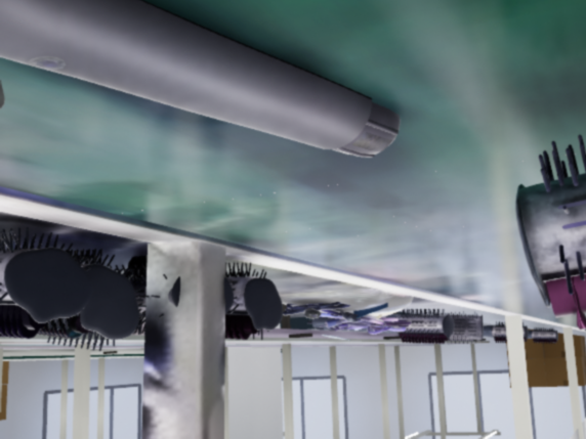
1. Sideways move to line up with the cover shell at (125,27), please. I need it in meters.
Left 0.061 m
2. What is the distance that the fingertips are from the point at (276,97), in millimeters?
207 mm
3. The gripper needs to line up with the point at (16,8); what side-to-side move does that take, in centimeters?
Left 8.4 cm
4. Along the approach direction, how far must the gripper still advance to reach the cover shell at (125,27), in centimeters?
14.2 cm
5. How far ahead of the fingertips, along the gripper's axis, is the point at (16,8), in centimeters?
12.0 cm
